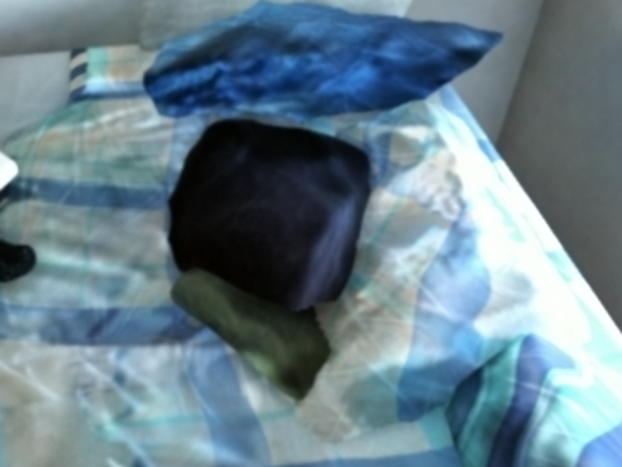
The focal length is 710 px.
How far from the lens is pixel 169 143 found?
1.281 metres

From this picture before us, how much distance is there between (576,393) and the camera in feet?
2.971

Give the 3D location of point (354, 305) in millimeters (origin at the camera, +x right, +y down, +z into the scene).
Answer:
(59, 100, 1002)

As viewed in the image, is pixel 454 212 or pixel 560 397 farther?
pixel 454 212

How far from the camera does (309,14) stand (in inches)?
58.15

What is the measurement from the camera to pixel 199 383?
0.941m

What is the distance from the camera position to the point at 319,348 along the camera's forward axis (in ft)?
3.114

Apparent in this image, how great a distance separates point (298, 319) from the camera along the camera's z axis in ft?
3.228

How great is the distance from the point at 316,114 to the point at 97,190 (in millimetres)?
426

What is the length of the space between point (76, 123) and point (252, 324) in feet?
1.956

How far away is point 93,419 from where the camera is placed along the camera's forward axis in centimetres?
88.7

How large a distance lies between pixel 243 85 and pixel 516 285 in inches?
24.60

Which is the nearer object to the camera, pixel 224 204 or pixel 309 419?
pixel 309 419

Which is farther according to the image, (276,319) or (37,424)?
(276,319)

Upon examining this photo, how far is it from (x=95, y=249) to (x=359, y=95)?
0.585 metres

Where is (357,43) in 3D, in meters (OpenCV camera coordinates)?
(0.090, -0.374, 1.397)

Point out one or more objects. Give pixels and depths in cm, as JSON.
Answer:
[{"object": "green cloth", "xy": [242, 319], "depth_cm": 96.6}, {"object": "dark puffy square", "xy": [267, 226], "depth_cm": 102.4}, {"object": "blue pillow", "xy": [261, 74], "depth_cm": 134.1}]

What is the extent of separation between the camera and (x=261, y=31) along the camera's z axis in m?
1.388
